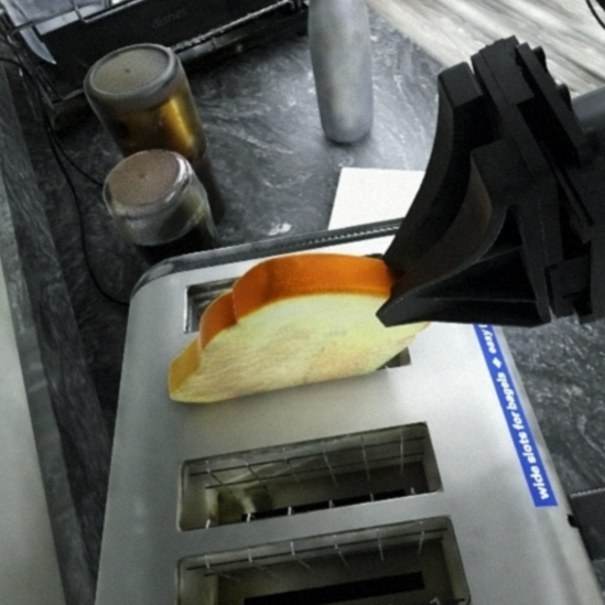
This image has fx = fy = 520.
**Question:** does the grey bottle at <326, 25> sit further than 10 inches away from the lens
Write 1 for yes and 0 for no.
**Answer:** 1

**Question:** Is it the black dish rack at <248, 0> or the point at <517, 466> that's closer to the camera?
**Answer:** the point at <517, 466>

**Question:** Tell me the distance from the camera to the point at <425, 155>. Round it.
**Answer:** 25 inches

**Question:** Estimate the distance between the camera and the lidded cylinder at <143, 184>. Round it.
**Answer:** 17 inches

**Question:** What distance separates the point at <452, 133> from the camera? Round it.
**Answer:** 7 inches

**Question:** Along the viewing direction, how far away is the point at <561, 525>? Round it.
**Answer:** 10 inches

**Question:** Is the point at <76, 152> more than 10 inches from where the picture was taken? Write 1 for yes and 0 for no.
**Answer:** 1

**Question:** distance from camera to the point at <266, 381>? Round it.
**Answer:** 11 inches

